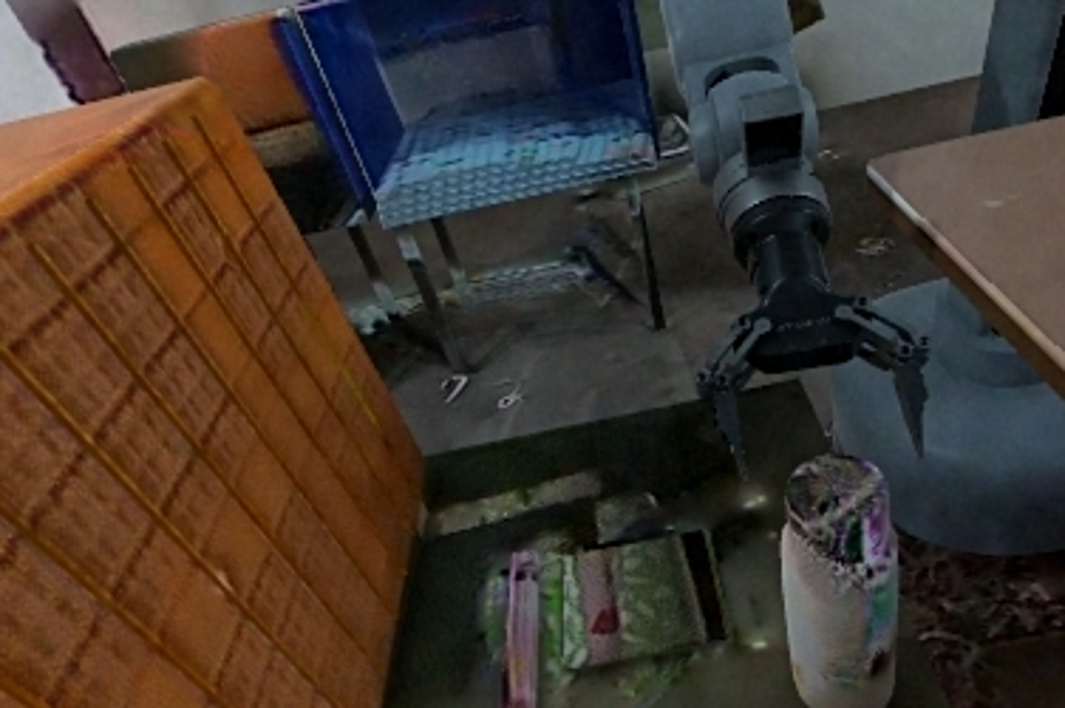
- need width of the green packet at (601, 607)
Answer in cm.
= 13.4
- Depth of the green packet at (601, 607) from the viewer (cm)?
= 61.3
